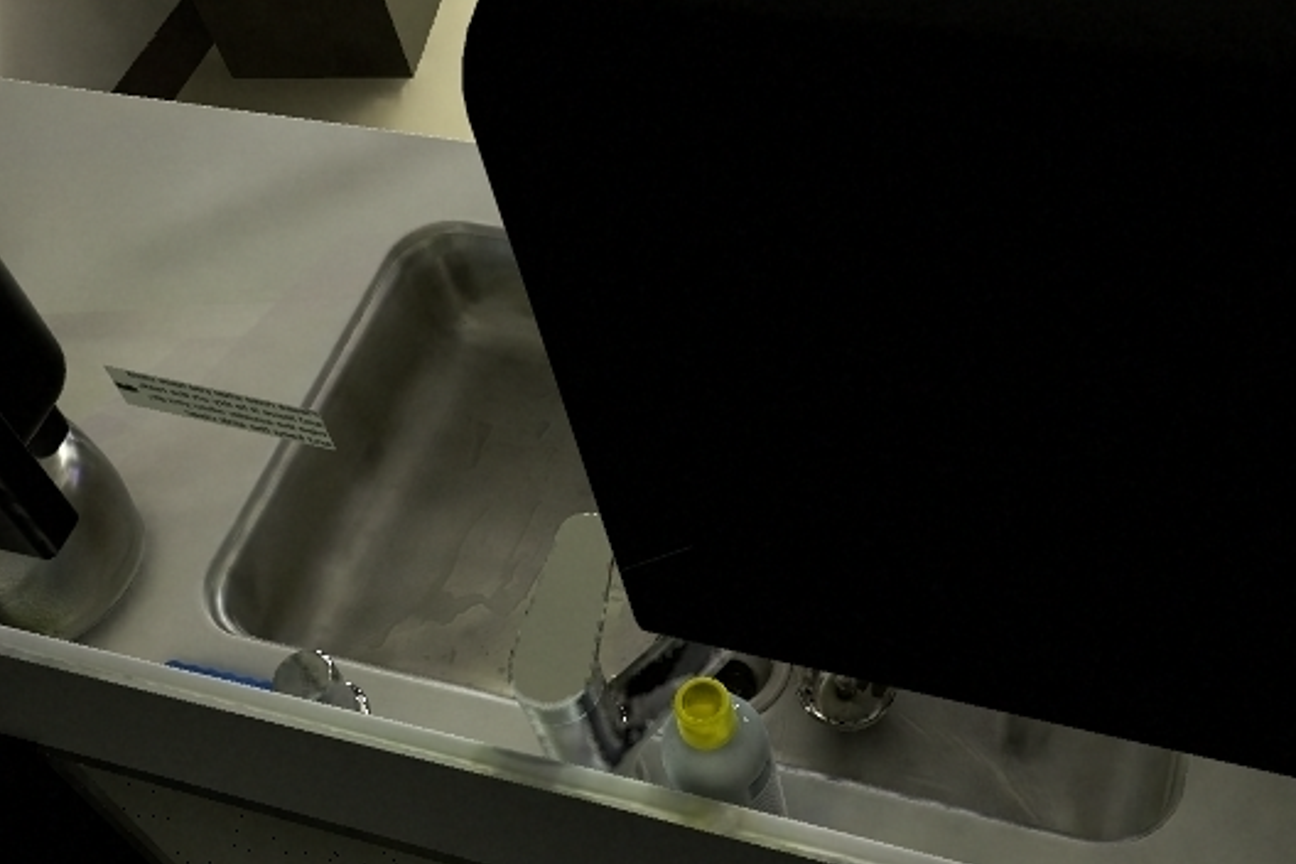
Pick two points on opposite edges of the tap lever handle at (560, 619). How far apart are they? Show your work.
Physical size ≈ 12.5 cm
Edges: (551, 723), (569, 518)
Apparent size = √((569 - 551)² + (723 - 518)²) = 206 px
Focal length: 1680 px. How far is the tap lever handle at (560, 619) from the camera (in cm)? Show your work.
Depth = focal length · physical size / apparent size = 1680 · 12.5 / 206 = 101.9 cm
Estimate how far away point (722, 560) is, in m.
0.694
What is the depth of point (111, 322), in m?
1.454
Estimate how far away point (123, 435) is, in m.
1.374
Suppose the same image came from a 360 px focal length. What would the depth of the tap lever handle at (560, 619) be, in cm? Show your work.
Depth = focal length · physical size / apparent size = 360 · 12.5 / 206 = 21.8 cm
